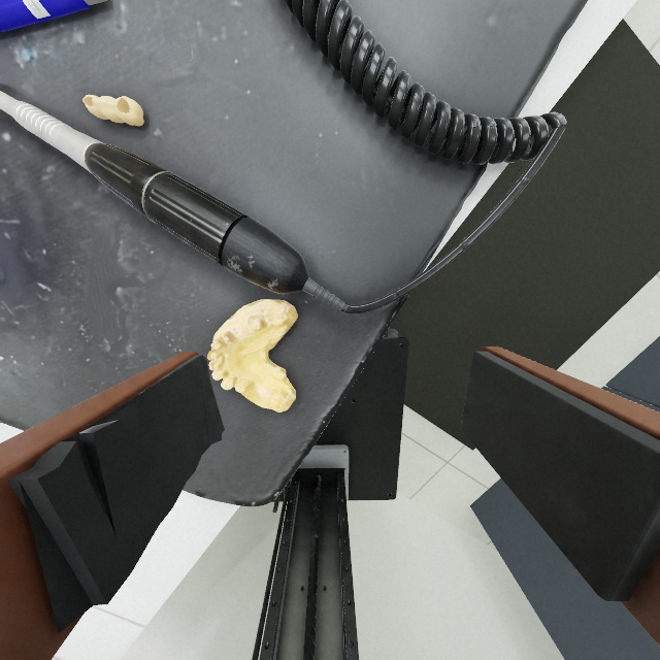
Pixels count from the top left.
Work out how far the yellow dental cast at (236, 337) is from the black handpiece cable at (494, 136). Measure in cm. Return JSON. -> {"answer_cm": 16.8}
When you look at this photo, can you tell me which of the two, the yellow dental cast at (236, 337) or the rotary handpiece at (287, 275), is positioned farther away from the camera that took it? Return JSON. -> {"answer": "yellow dental cast"}
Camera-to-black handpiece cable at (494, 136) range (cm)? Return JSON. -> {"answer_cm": 10.3}
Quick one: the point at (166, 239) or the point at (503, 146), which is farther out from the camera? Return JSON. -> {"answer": "point at (166, 239)"}
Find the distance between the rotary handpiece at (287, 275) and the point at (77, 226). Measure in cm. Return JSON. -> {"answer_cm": 13.3}
